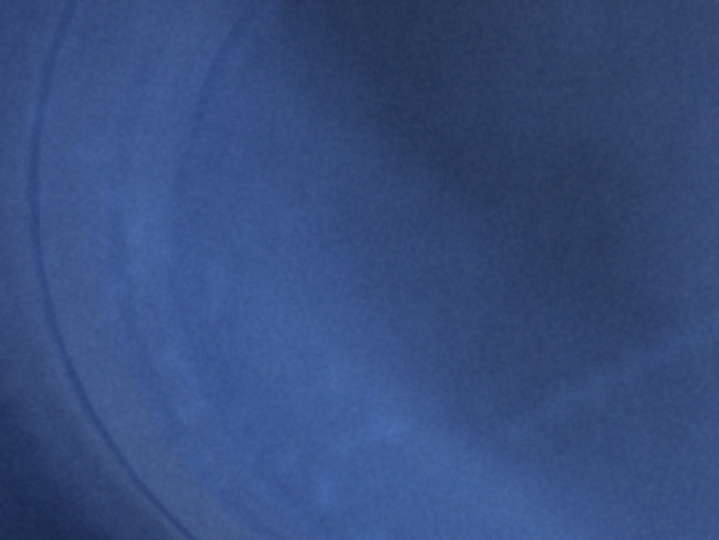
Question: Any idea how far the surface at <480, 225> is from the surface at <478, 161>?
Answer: 0.010 meters

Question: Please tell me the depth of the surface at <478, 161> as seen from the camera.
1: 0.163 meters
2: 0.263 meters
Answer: 1

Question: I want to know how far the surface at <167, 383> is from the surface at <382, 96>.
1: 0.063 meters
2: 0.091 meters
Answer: 1

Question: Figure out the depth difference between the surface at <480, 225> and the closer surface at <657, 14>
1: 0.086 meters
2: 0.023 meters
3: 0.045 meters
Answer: 2

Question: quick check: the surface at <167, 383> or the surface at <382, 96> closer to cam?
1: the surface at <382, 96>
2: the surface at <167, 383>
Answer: 1

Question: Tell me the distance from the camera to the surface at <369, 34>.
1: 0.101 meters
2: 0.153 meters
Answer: 2

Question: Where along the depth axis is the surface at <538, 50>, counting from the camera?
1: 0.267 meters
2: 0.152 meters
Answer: 2

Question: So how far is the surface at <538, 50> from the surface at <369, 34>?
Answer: 0.020 meters

